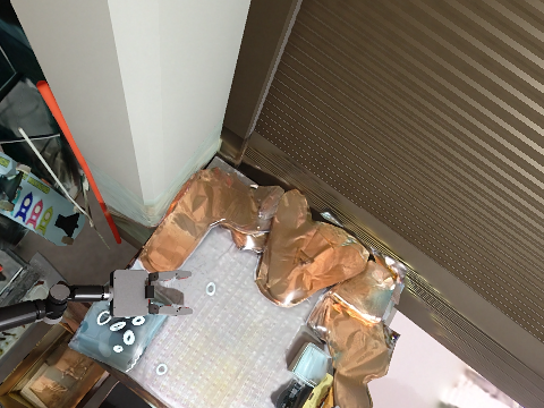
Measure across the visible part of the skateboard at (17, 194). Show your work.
Real span ≈ 20.6 cm
Opposite edges: (5, 216), (30, 172)
Span in the image = √((30 − 5)² + (216 − 172)²) = 51 px
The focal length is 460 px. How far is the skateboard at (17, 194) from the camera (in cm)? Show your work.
Depth = focal length × real span / span in the image = 460 × 20.6 / 51 = 185.8 cm
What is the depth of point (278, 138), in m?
1.54
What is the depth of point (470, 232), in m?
1.30
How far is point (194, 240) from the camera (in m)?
1.68
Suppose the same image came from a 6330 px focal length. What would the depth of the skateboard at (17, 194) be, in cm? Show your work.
Depth = focal length × real span / span in the image = 6330 × 20.6 / 51 = 2556.8 cm
